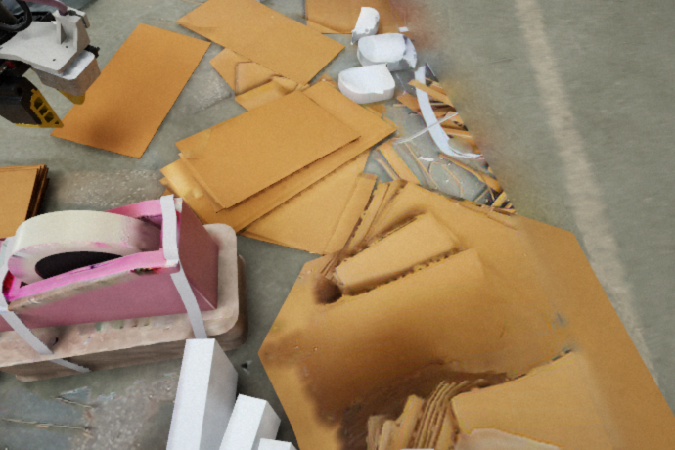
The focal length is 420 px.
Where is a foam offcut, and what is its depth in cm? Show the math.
Location: (400, 46)
Edge pixels: (357, 52), (415, 52)
Span in pixels = 415 - 357 = 58 px
Real span: about 9.3 cm
Distance from the camera = focal length * real span / span in pixels = 420 * 9.3 / 58 = 67.3 cm
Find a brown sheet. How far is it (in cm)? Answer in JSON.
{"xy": [127, 128], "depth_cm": 56.0}
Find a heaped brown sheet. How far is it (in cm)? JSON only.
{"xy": [278, 191], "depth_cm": 52.9}
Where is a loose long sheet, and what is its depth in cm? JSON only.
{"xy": [294, 50], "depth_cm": 66.4}
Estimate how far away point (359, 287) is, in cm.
44.4
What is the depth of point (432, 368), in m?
0.375
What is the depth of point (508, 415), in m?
0.333
